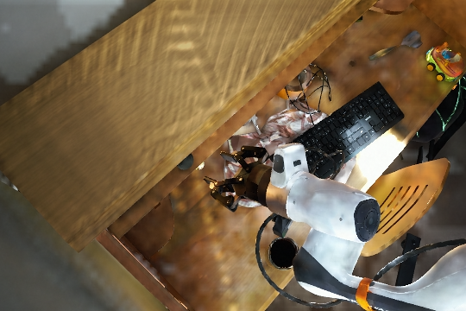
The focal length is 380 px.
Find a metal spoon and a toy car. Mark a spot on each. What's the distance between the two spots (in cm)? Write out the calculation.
Metal spoon: at (417, 41), depth ≈ 124.6 cm
Toy car: at (437, 61), depth ≈ 120.1 cm
Difference in the image plane ≈ 8.8 cm
Depth difference = 124.6 - 120.1 = 4.5 cm
Distance = √(difference in the image plane² + depth difference²) = √(8.8² + 4.5²) = 9.9 cm
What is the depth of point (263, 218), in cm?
99.5
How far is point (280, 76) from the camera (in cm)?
70.8
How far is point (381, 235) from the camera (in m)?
1.037
